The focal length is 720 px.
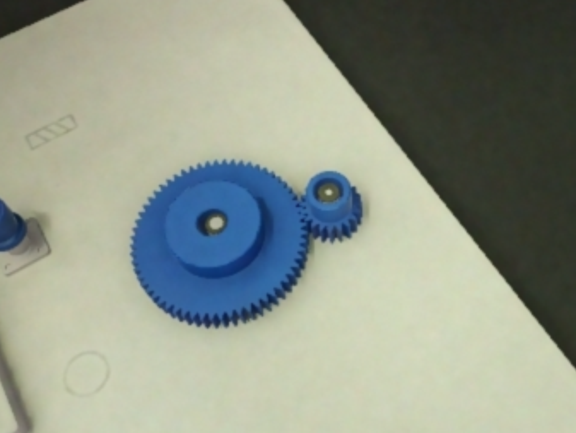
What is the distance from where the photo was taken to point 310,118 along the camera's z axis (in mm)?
287

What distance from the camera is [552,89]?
0.287 meters

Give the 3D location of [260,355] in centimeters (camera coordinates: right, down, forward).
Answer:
(-0.9, 4.7, 24.5)

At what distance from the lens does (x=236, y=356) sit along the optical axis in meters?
0.246

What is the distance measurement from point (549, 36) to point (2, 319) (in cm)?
24.4

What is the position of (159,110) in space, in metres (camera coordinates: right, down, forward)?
(-0.051, -0.043, 0.297)

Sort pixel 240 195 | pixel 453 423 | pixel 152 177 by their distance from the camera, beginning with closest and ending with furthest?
pixel 453 423, pixel 240 195, pixel 152 177

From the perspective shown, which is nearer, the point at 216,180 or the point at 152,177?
the point at 216,180

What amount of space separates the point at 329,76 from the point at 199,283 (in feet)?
0.342

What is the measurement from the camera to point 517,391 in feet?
0.749

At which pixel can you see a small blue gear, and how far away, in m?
(329, 214), 0.247 m

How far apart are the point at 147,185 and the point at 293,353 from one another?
0.290 feet

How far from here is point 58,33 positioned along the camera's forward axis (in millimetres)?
322

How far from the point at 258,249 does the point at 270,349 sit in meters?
0.035

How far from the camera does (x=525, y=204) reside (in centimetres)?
26.5

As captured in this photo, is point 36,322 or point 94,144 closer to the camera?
point 36,322

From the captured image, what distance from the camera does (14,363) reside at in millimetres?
255

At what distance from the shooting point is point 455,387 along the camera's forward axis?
0.232 metres
